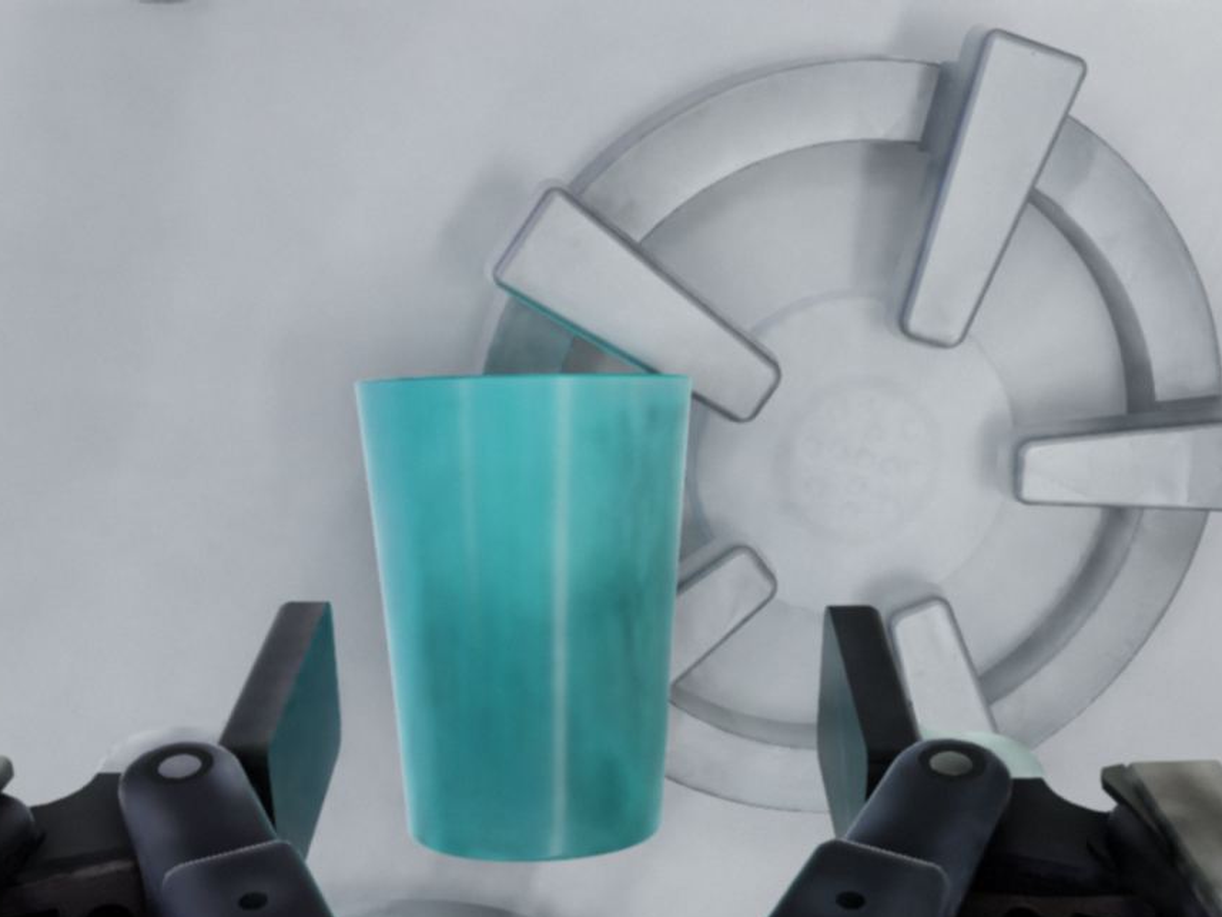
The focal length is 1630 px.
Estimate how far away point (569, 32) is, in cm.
25.9
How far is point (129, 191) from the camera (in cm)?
25.7
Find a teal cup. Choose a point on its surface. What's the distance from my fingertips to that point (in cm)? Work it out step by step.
Where the fingertips would meet: pixel (584, 655), depth ~ 21.2 cm
Teal cup: pixel (531, 705), depth ~ 22.2 cm
Forward = object depth - fingertip depth = 22.2 - 21.2 = 1.0 cm
Right of the fingertips ~ -0.7 cm
Down from the fingertips ~ 0.7 cm
Straight-line distance = sqrt(forward**2 + right**2 + down**2) = sqrt(1.0**2 + (-0.7)**2 + 0.7**2) = 1.4 cm
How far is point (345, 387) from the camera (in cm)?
27.1
